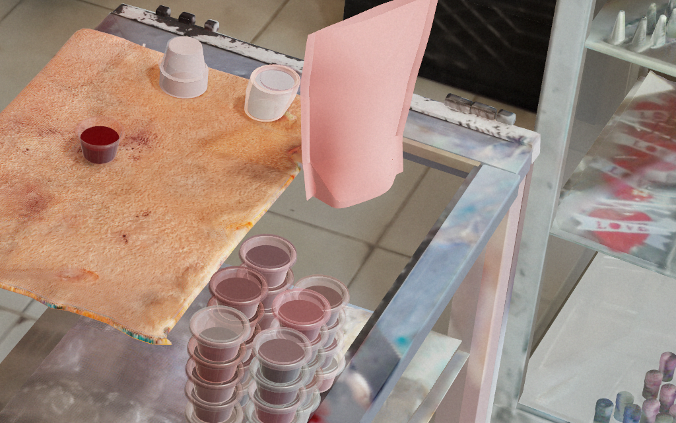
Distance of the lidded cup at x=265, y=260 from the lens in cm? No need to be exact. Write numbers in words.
One hundred ninety-six centimetres

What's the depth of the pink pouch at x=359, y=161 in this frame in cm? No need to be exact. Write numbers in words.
Two hundred seventeen centimetres

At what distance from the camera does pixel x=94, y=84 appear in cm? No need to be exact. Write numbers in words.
Two hundred thirty-one centimetres

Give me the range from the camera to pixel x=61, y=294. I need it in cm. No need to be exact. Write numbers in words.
Two hundred seven centimetres

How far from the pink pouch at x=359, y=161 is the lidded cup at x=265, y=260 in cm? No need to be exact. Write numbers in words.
Twenty-five centimetres

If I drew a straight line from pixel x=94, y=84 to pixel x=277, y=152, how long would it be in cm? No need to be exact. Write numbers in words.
Twenty centimetres

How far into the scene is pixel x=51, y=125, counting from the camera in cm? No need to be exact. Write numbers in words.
Two hundred twenty-six centimetres

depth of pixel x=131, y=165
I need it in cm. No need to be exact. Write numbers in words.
Two hundred twenty-two centimetres

